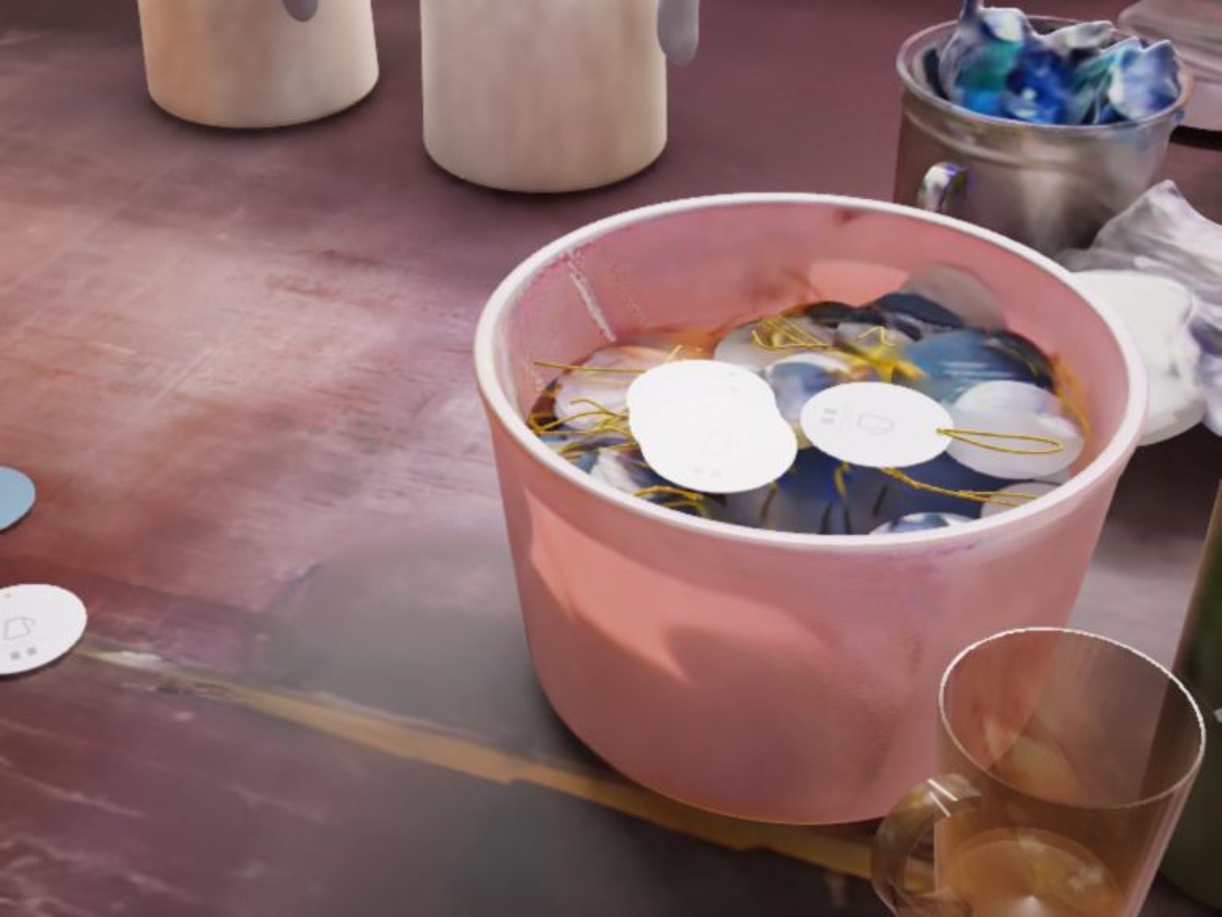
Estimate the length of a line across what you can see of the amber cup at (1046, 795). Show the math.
Physical size ≈ 7.1 cm
Edge pixels: (935, 748), (1167, 846)
Apparent size = √((1167 - 935)² + (846 - 748)²) = 252 px
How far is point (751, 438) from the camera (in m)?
0.576
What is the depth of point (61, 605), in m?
0.670
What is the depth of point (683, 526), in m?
0.496
